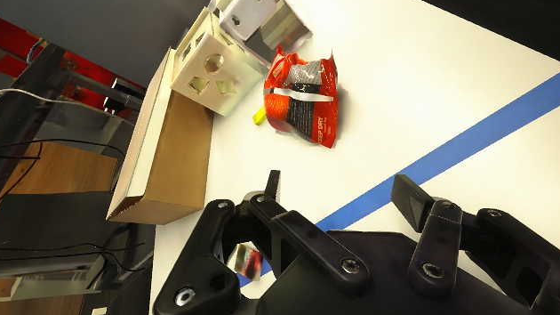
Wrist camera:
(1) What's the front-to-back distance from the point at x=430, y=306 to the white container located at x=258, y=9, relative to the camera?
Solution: 11.7 inches
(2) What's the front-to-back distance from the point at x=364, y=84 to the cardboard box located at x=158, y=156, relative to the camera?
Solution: 5.9 inches
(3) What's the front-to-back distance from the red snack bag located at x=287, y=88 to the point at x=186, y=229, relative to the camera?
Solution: 8.0 inches
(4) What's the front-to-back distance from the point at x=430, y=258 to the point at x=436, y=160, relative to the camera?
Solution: 5.5 inches
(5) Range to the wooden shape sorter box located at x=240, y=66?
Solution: 18.0 inches
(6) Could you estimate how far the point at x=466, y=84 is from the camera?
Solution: 8.4 inches
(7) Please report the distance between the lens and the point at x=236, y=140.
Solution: 19.0 inches
